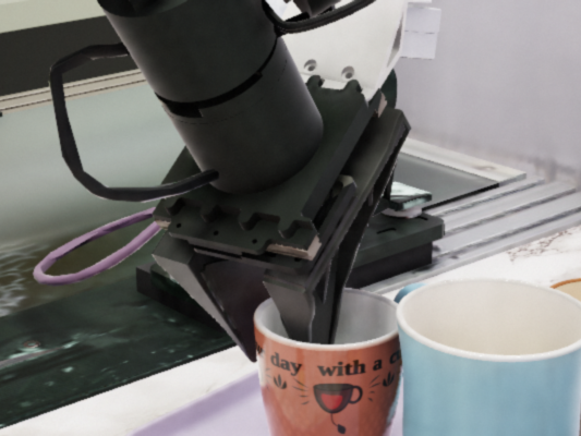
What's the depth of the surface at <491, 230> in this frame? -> 1007mm
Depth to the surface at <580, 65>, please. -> 1075mm
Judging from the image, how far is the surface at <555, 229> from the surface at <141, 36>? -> 546mm
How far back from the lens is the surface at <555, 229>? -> 1011mm
